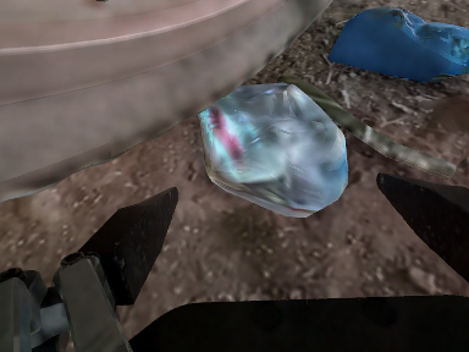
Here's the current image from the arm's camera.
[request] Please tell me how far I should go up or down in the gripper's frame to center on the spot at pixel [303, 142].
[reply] up: 0.018 meters
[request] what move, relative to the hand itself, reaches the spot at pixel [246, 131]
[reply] left: 0.015 meters, up: 0.020 meters, forward: 0.023 meters
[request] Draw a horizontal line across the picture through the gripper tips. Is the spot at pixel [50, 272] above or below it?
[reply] below
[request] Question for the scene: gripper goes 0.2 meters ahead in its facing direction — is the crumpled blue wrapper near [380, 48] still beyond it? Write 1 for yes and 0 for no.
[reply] 0
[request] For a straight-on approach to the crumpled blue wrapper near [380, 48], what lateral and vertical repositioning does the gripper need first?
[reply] right: 0.089 meters, up: 0.072 meters
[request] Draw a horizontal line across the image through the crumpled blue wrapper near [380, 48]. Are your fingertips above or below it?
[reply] below
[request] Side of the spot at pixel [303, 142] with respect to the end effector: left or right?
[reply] right
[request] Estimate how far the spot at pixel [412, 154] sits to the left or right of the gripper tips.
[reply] right: 0.083 meters
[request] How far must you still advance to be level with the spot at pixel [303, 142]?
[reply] approx. 0.007 meters
